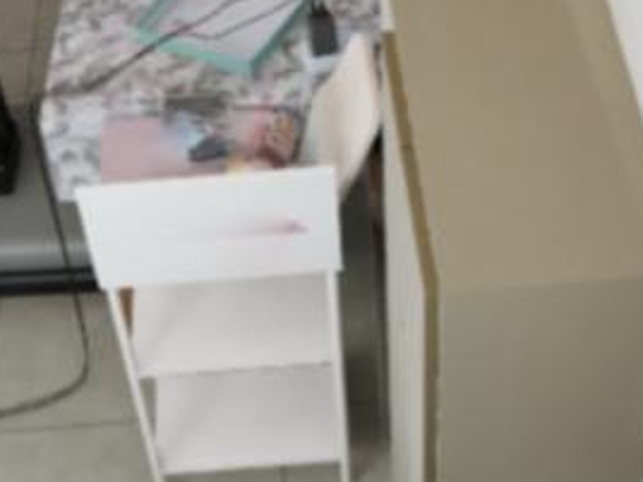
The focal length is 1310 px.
- distance the spot at (25, 224) and the spot at (1, 15)
[A] 0.5 meters [B] 1.0 meters [C] 0.1 meters [D] 0.2 meters
- [B] 1.0 meters
- which is nearer, the white storage trolley at pixel (195, 279) or the spot at (356, 396)
[A] the white storage trolley at pixel (195, 279) [B] the spot at (356, 396)
- [A] the white storage trolley at pixel (195, 279)
- how far away is the spot at (1, 15) from the camera in this shot
[A] 32.1 meters [B] 15.4 meters [C] 3.5 meters [D] 7.4 meters
- [C] 3.5 meters
